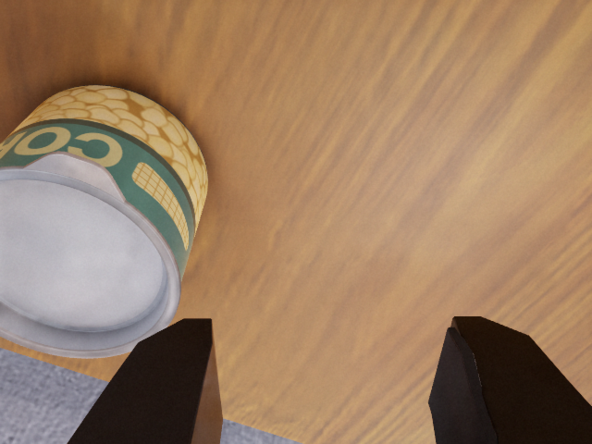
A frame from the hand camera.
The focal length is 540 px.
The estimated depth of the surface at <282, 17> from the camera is 6.2 inches.
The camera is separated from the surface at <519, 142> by 7.1 inches.
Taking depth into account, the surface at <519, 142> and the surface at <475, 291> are 2.7 inches apart.
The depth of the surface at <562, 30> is 6.2 inches.
